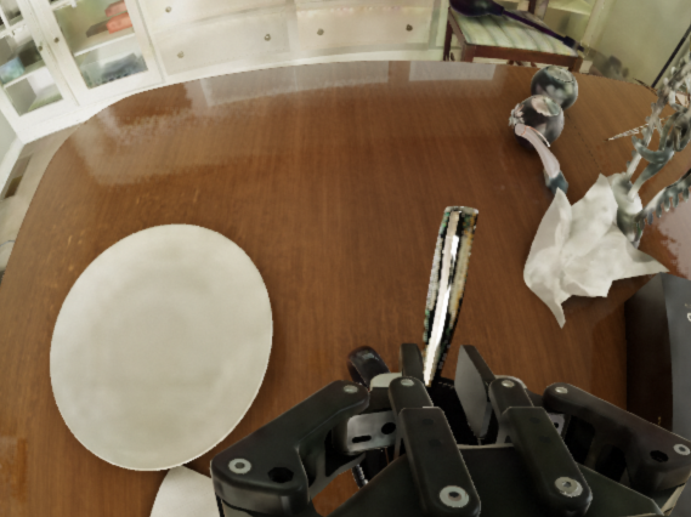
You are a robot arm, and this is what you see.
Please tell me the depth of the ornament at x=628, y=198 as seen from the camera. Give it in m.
It's about 0.348 m away.
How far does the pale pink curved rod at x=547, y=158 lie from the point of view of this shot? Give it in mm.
Around 380 mm.
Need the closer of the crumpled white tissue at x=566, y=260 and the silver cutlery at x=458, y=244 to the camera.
The nearer one is the silver cutlery.
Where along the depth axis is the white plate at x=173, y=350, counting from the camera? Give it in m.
I'd say 0.297 m.
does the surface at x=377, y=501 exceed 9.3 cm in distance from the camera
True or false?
false
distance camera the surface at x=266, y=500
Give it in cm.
The depth is 7.1 cm.
